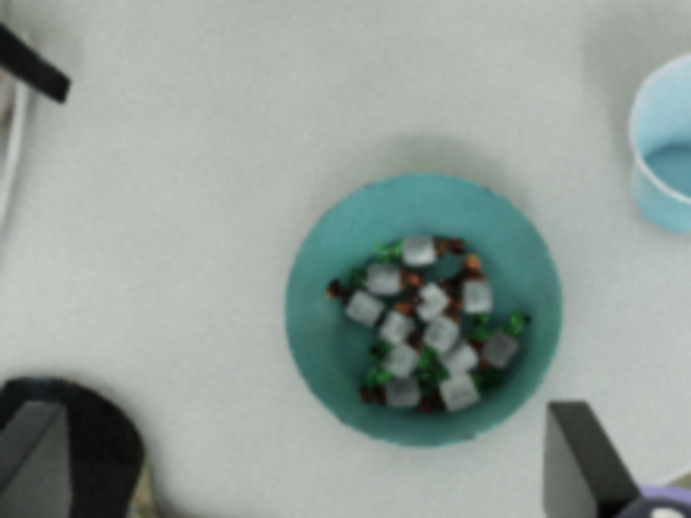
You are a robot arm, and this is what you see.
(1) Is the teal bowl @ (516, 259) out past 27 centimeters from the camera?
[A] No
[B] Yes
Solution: [B]
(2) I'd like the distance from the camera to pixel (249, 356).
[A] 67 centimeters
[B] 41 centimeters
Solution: [A]
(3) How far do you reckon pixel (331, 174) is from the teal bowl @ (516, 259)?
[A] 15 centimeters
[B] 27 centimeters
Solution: [A]
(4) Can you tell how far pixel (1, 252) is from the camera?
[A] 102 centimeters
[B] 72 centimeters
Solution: [B]
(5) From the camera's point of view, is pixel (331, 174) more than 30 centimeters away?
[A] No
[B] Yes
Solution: [B]
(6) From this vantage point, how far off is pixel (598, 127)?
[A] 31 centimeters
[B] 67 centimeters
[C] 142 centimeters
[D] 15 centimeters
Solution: [B]
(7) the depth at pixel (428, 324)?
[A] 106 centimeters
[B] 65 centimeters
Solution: [B]
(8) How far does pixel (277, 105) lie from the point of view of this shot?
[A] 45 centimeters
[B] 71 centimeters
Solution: [B]
